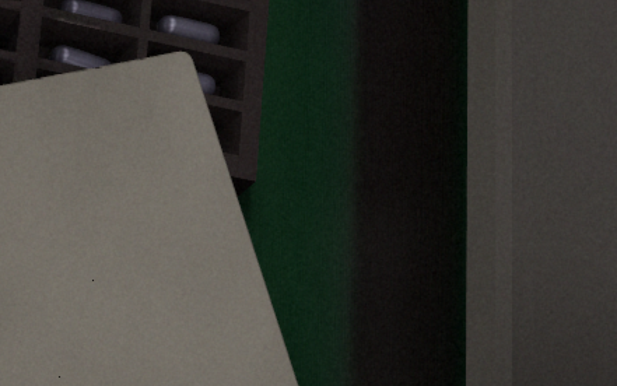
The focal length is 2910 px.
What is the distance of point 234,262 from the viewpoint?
2.55 meters

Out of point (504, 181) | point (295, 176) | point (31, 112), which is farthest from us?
point (295, 176)

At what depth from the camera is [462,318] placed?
8.944 ft

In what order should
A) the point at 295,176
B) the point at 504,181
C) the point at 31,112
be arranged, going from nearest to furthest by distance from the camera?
the point at 504,181 → the point at 31,112 → the point at 295,176

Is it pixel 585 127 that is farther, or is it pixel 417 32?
pixel 417 32

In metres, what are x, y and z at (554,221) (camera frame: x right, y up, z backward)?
(0.123, -0.014, -1.448)

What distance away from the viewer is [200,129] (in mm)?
2580

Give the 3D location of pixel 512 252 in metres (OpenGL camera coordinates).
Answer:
(0.101, -0.029, -1.433)

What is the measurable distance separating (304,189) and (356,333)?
14.3cm

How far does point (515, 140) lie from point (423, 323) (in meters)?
1.26

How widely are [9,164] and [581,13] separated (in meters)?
1.08

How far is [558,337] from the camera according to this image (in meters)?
1.43

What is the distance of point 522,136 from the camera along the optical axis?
4.777ft

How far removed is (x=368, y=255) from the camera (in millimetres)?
2708

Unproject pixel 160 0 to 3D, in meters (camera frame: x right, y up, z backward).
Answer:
(-0.134, 0.174, -2.632)

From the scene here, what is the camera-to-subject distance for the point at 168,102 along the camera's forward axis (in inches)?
101.42

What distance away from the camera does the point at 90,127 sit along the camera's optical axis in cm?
253.8

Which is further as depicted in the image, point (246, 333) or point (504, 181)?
point (246, 333)

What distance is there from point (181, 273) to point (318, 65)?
1.039ft

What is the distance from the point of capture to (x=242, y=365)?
8.281 feet

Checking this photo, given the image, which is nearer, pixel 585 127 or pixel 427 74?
pixel 585 127

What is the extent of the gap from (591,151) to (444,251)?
4.181 ft
